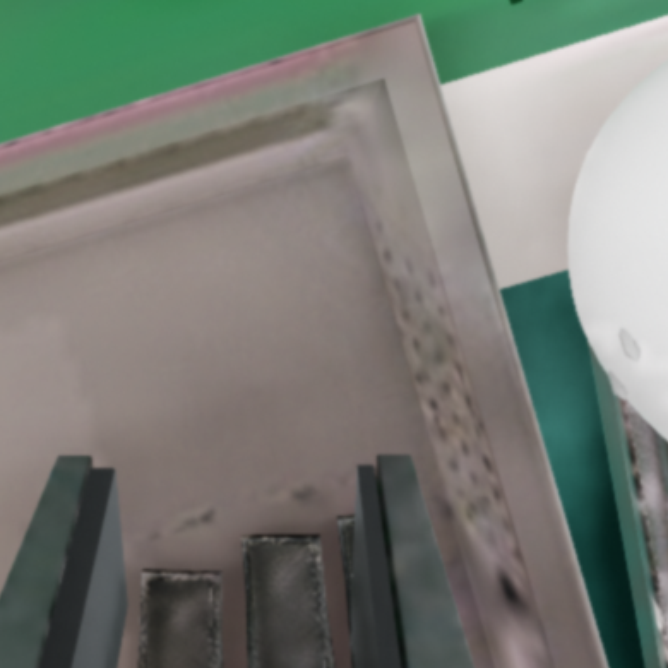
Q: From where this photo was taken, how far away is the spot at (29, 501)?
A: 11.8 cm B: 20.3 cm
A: B
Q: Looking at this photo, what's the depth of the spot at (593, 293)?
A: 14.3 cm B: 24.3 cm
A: A
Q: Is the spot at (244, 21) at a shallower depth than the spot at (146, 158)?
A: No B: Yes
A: A
